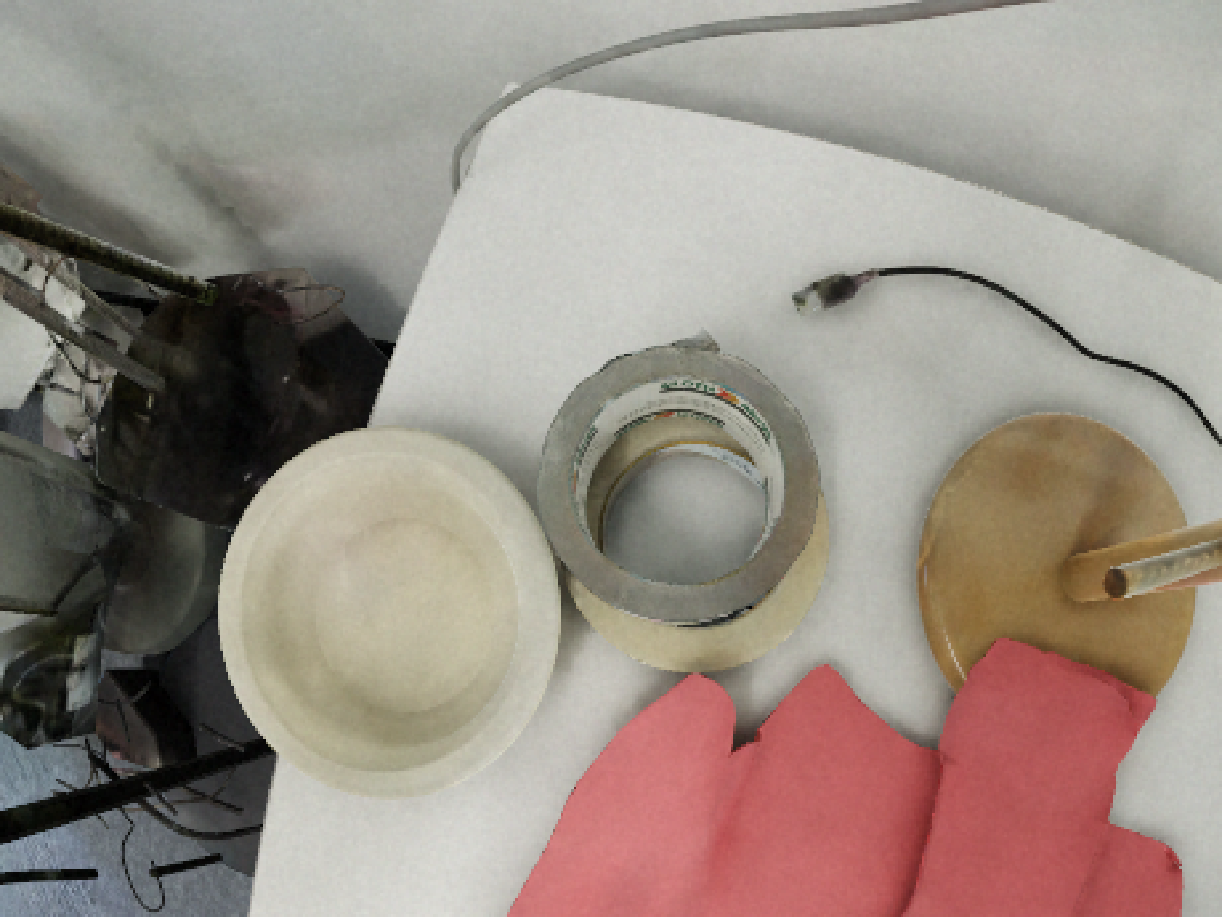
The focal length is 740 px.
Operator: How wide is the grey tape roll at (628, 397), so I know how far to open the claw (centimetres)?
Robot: 10.2
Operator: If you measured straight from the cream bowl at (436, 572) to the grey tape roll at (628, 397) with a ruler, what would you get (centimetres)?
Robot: 12.8
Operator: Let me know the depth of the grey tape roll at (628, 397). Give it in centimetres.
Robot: 27.6
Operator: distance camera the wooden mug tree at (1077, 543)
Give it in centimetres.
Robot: 31.3
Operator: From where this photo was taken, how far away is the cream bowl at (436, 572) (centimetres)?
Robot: 32.9
